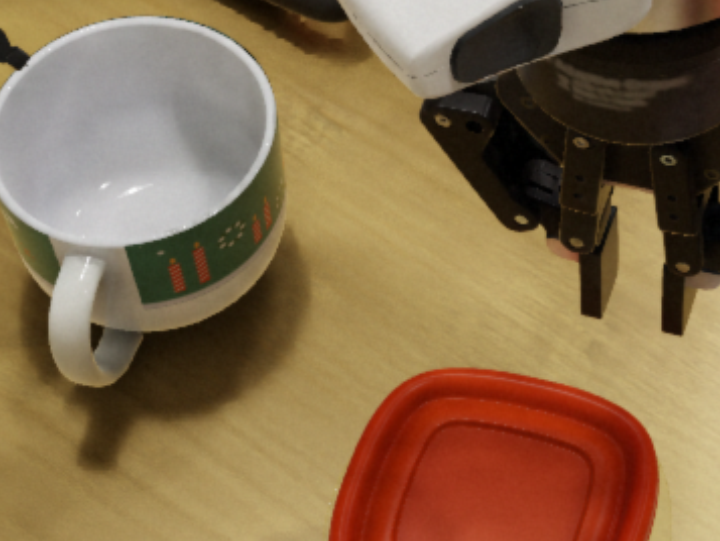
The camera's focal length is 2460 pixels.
<question>What's the z-distance of the spot at (1, 9) from the camera (centimeters)? Roughly is fine. Spell it out.</question>
<answer>One hundred seventeen centimetres</answer>
<question>Which is closer to where the photo was taken from, the spot at (634, 348) or the spot at (604, 91)?</question>
<answer>The spot at (604, 91)</answer>
<question>Tell me the distance from the viewpoint to the spot at (144, 154). Give it in centimeters. Roughly is fine. Spell it out.</question>
<answer>One hundred nine centimetres</answer>
<question>what depth is the spot at (41, 459) at
Give it in centimeters. Roughly is fine. Spell it out.</question>
<answer>One hundred two centimetres</answer>
<question>How far is the spot at (120, 223) from where the picture was taken (centimeters)? Roughly is fine. Spell it out.</question>
<answer>One hundred eight centimetres</answer>
<question>How far away does the spot at (382, 219) sit from the point where this was shot (centimeters)? Roughly is fine. Spell it out.</question>
<answer>One hundred eight centimetres</answer>
